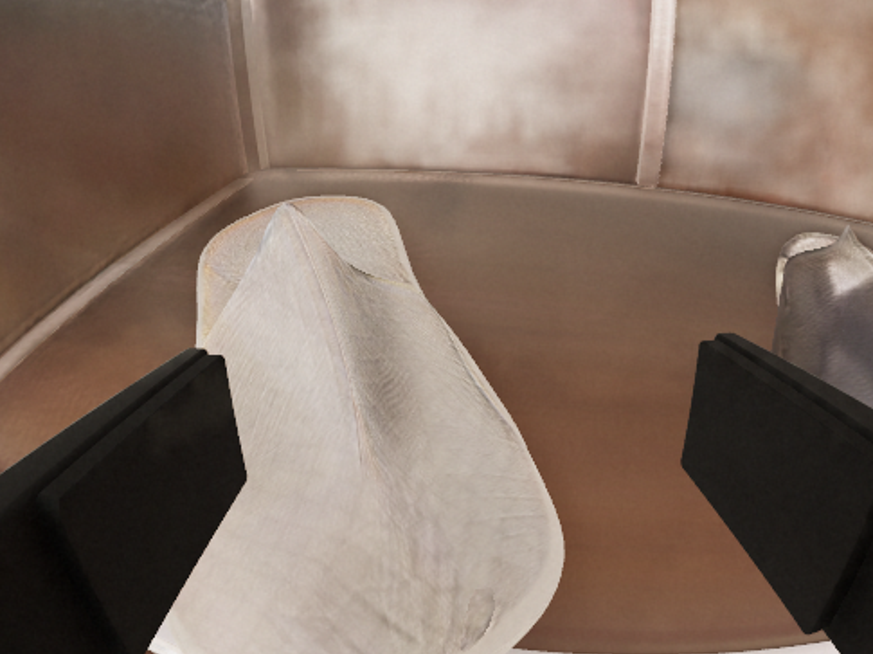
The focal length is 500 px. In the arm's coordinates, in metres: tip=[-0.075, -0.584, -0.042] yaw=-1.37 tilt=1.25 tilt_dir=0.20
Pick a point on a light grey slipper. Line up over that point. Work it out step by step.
Light grey slipper: pixel (422, 530)
Spot straight below the gripper: (461, 567)
Error right in the picture ~ -0.008 m
Error up in the picture ~ 0.009 m
Picture right, in the arm's axes = (cos(yaw), sin(yaw)) = (cos(-1.37), sin(-1.37)) = (0.199, -0.980)
Picture up, in the arm's axes = (-sin(yaw), cos(yaw)) = (0.980, 0.199)
Move = error right * picture right + error up * picture up = -0.008 * (0.199, -0.980) + 0.009 * (0.980, 0.199) = (0.007, 0.010) m
New position = tip + move = (-0.075, -0.584) + (0.007, 0.010) = (-0.068, -0.574) m
Distance to move = sqrt(0.007**2 + 0.010**2) = 0.012 m
Lined up before moving (within 0.02 m)? 0.012 < 0.02, so yes
